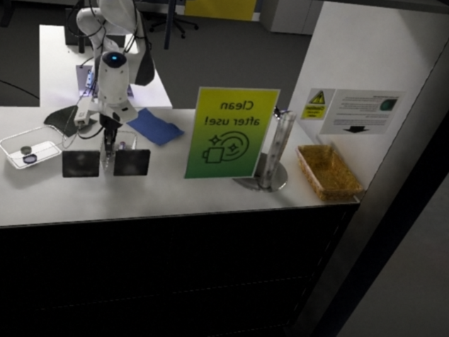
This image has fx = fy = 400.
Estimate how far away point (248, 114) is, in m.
1.013
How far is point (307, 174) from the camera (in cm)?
139.8
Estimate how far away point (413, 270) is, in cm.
235.5
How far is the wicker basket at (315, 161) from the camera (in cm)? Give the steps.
True size ≈ 24.4 cm
Edge pixels: (306, 145), (345, 199)
Size in the image = √((345 − 306)² + (199 − 145)²) = 67 px
Distance = focal length × true size / size in the image = 400 × 24.4 / 67 = 145.7 cm
